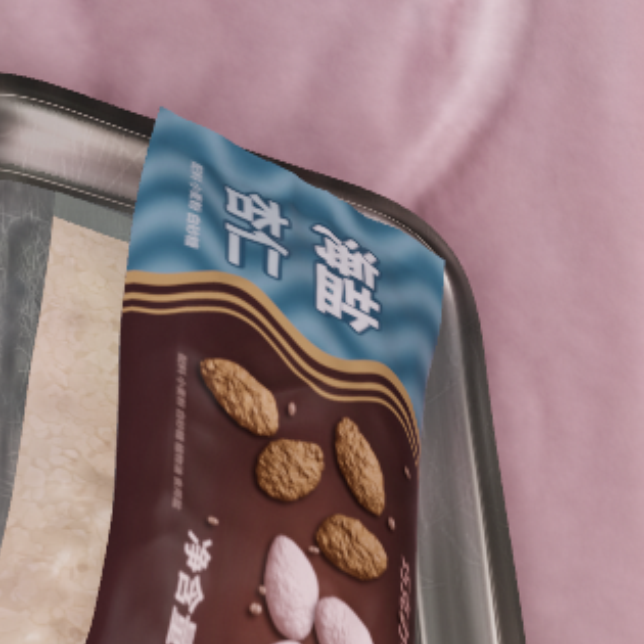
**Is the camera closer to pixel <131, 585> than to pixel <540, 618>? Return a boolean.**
true

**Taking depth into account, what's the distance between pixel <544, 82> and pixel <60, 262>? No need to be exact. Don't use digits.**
ten inches

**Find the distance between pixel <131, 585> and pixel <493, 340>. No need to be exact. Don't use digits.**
eight inches

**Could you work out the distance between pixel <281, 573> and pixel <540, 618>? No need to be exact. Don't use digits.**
five inches

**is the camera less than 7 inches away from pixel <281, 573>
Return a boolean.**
false

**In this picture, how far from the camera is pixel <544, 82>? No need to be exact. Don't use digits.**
twenty-four inches

